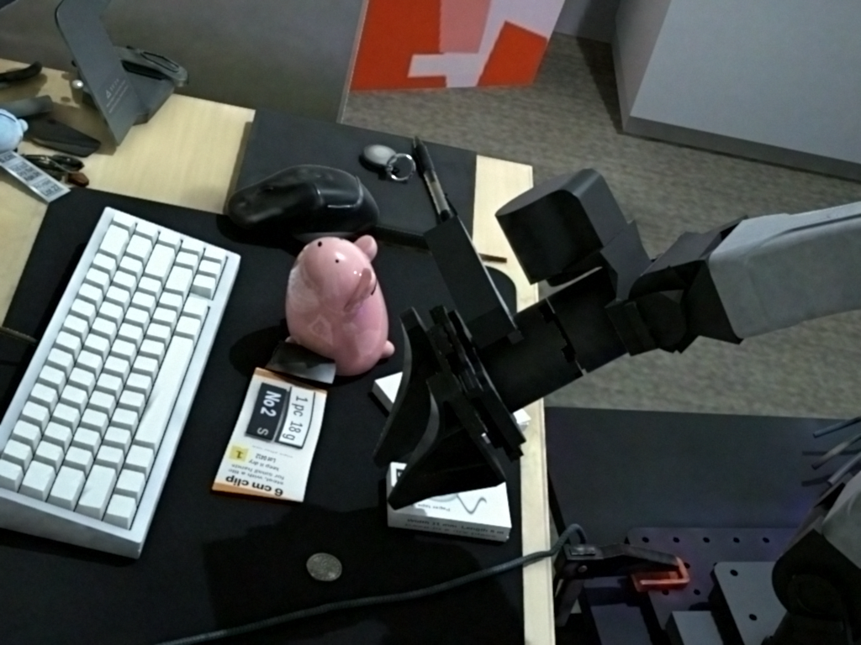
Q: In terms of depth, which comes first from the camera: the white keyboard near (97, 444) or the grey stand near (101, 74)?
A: the white keyboard
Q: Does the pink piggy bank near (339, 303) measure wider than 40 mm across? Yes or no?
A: yes
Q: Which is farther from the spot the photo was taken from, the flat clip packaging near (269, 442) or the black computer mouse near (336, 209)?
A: the black computer mouse
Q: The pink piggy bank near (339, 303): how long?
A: about 113 mm
